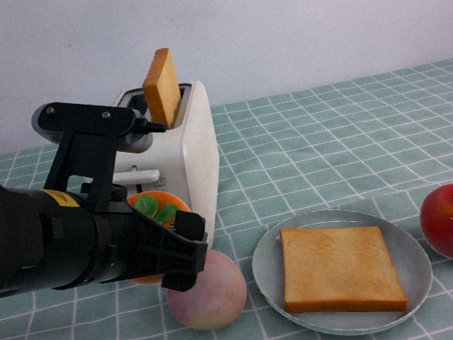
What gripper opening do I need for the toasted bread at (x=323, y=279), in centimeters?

11.1

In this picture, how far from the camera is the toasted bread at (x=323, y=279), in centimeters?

45.6

